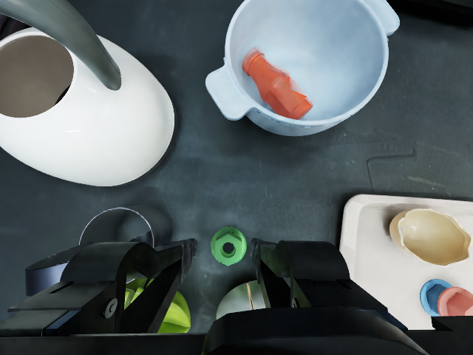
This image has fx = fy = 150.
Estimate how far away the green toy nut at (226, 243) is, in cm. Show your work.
Physical span ≈ 3.2 cm
Edges: (215, 232), (241, 258)
Apparent span = √((241 - 215)² + (258 - 232)²) = 37 px
Distance from the camera = focal length · physical span / apparent span = 150 · 3.2 / 37 = 13.0 cm
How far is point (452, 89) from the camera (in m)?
0.165
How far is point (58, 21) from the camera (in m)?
0.062
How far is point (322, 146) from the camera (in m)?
0.156
